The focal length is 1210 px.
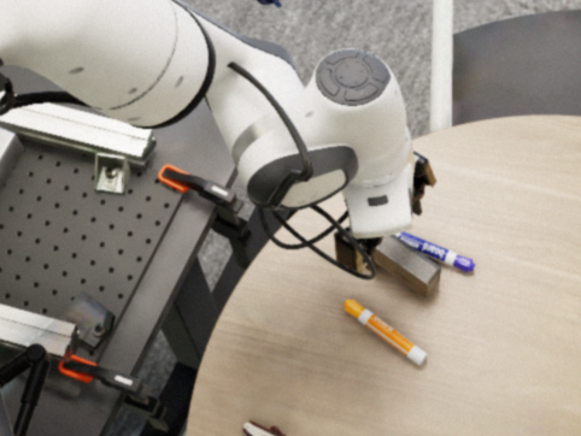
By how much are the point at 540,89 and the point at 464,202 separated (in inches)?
17.12

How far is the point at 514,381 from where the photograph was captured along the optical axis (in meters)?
1.458

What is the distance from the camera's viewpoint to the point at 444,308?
150.0cm

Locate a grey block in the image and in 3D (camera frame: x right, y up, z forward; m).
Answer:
(414, 269), at (0.150, -0.062, 1.469)

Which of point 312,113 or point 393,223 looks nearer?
point 312,113

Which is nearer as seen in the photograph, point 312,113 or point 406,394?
point 312,113

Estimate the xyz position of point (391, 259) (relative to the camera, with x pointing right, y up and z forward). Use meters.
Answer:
(0.123, -0.051, 1.477)

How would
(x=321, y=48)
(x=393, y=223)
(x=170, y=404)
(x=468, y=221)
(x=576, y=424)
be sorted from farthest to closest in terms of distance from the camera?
(x=321, y=48), (x=170, y=404), (x=468, y=221), (x=576, y=424), (x=393, y=223)

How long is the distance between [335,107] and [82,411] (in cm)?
54.0

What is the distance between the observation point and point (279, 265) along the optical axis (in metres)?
1.536

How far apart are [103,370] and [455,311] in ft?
1.423

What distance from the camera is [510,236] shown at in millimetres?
1532

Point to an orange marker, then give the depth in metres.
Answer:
(409,346), 1.466 metres

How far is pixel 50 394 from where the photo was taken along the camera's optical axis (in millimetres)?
1458

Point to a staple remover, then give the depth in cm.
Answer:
(257, 435), 143.3 cm

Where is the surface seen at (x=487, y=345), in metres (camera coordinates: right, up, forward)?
(0.242, -0.157, 1.478)

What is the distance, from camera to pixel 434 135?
159.4cm

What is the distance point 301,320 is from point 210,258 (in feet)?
2.745

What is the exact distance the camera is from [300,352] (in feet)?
4.888

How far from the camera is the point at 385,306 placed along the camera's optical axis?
1506mm
